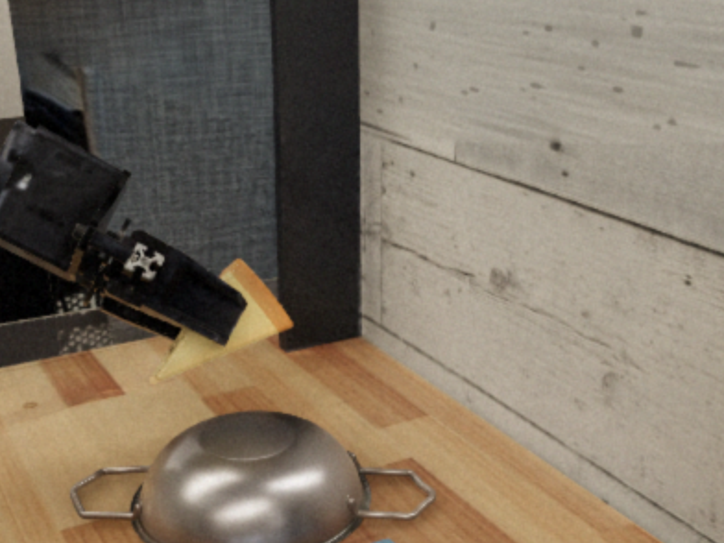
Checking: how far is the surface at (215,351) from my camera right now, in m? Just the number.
0.392
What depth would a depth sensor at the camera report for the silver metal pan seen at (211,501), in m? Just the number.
0.371
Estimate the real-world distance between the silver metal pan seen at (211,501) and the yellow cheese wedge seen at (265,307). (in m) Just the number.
0.078
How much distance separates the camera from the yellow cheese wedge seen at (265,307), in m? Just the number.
0.399
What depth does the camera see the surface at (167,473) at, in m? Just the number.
0.387
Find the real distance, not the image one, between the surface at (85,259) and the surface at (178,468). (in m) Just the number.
0.088
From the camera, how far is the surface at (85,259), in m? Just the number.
0.393
